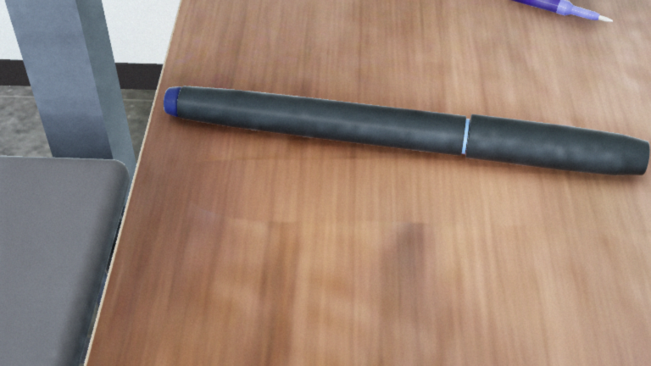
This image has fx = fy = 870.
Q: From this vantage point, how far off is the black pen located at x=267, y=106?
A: about 270 mm
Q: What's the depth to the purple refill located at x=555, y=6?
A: about 321 mm
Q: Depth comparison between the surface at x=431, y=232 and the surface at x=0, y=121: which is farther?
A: the surface at x=0, y=121
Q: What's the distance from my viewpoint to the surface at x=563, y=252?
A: about 245 mm
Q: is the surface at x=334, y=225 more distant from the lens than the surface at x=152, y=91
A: no
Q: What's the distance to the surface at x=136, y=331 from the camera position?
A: about 226 mm
